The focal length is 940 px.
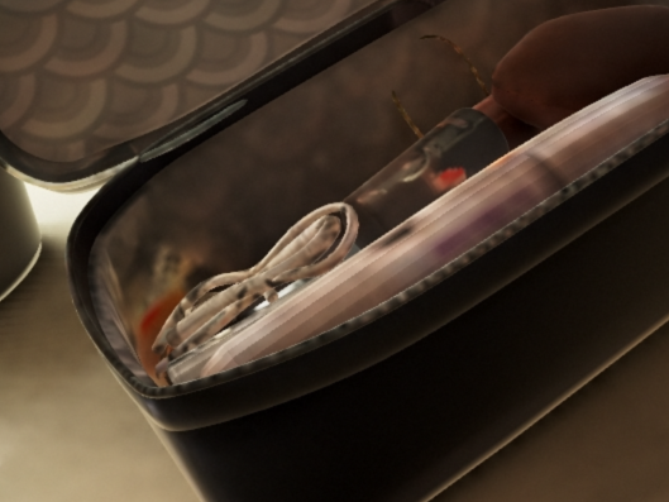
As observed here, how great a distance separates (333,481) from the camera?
0.540ft

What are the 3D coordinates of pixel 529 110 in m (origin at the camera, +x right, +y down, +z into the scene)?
(0.047, -0.034, 0.229)

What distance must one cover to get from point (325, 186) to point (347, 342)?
12.0cm

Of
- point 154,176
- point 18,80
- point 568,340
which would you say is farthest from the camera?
point 18,80

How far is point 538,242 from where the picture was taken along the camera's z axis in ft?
0.523

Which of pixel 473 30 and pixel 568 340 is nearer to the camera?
pixel 568 340

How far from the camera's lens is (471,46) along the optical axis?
0.278 meters

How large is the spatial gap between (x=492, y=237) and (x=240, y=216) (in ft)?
0.390

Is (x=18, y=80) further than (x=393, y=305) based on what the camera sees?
Yes

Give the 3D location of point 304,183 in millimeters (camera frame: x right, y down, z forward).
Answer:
(-9, -19, 267)

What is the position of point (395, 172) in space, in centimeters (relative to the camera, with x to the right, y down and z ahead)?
(1.4, -1.8, 22.0)

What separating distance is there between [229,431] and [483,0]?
166mm

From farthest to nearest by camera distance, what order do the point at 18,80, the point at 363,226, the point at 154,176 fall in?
the point at 18,80 → the point at 154,176 → the point at 363,226

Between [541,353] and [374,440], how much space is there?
35mm

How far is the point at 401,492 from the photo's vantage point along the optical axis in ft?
0.558

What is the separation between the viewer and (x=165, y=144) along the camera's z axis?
0.828 feet

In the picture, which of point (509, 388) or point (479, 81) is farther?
point (479, 81)

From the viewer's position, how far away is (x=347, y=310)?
6.86 inches

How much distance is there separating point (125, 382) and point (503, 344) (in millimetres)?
68

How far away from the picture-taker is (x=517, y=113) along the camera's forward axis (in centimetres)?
23.4

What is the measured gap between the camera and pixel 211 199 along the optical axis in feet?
0.851

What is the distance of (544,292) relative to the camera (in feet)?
0.543

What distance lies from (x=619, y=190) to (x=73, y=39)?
0.179 m
